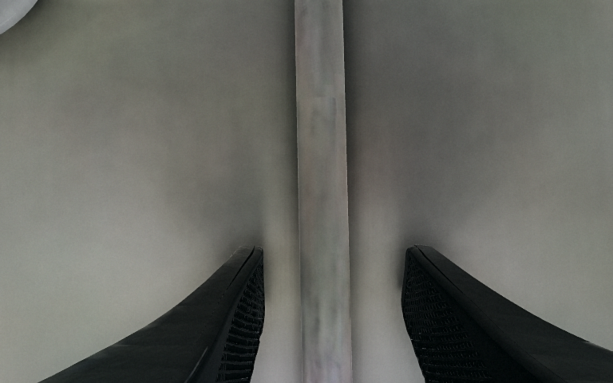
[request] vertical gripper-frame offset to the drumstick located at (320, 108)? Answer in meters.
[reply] Go 0.046 meters up.
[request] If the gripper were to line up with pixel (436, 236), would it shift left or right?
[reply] right
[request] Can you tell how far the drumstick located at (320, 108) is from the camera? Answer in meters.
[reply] Approximately 0.103 meters.
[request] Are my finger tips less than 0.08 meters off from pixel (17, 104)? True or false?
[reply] False
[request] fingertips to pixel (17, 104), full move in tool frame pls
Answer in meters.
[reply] It's 0.092 meters left, 0.047 meters up and 0.020 meters forward.
